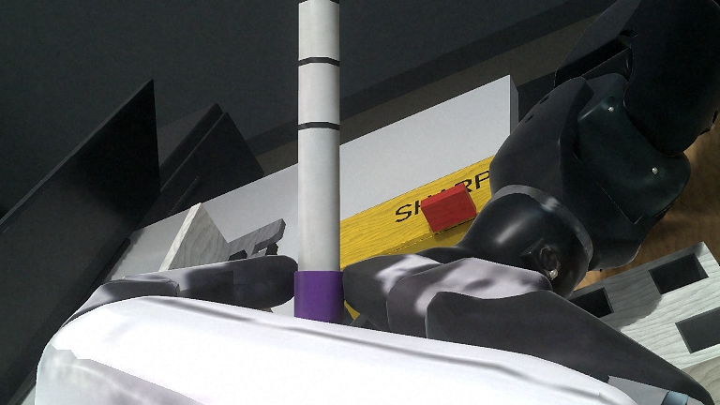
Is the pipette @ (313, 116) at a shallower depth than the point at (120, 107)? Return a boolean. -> True
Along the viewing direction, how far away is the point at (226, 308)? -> 124 millimetres
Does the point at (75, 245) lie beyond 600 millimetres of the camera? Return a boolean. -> True
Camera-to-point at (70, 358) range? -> 115 millimetres
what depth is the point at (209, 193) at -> 1909 millimetres
